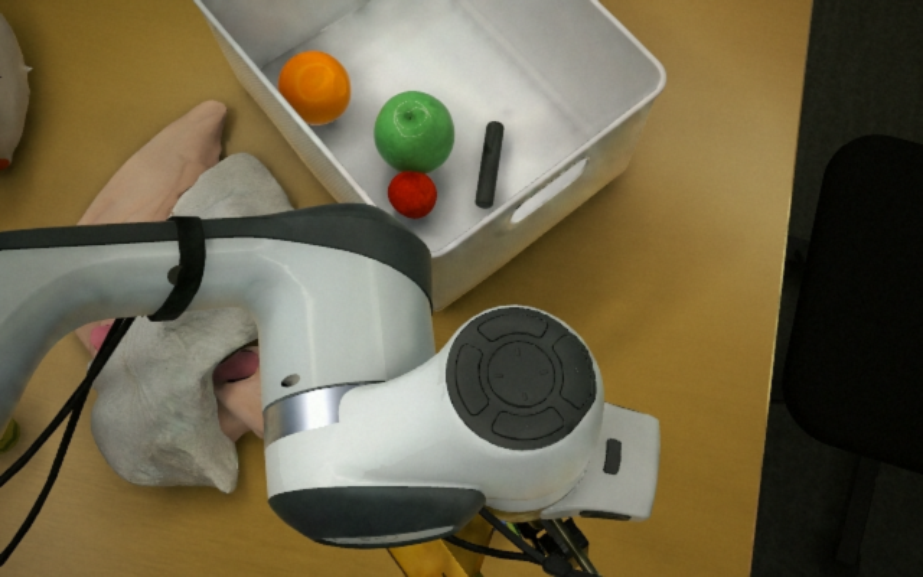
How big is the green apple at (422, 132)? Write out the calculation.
Physical size ≈ 8.0 cm
Edge pixels: (373, 132), (454, 132)
Size in pixels = 454 − 373 = 81 px
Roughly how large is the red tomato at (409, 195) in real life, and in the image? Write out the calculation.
Physical size ≈ 4.8 cm
Edge pixels: (388, 195), (436, 195)
Size in pixels = 436 − 388 = 48 px
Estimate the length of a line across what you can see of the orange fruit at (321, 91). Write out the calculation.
Physical size ≈ 7.5 cm
Edge pixels: (292, 57), (341, 114)
Size in pixels = √((341 − 292)² + (114 − 57)²) = 75 px
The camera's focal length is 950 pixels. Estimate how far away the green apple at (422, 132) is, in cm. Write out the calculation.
Depth = focal length × physical size / size in pixels = 950 × 8.0 / 81 = 93.8 cm
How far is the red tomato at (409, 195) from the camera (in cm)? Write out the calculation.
Depth = focal length × physical size / size in pixels = 950 × 4.8 / 48 = 95.0 cm
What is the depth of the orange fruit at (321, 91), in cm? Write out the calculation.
Depth = focal length × physical size / size in pixels = 950 × 7.5 / 75 = 95.0 cm
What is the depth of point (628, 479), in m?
0.56
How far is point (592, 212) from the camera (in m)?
0.97
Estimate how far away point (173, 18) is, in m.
1.07
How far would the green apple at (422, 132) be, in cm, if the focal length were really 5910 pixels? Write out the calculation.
Depth = focal length × physical size / size in pixels = 5910 × 8.0 / 81 = 583.7 cm
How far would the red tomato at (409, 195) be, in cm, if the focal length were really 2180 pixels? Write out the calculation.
Depth = focal length × physical size / size in pixels = 2180 × 4.8 / 48 = 218.0 cm
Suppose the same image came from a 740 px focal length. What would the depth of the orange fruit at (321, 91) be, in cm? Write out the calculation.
Depth = focal length × physical size / size in pixels = 740 × 7.5 / 75 = 74.0 cm
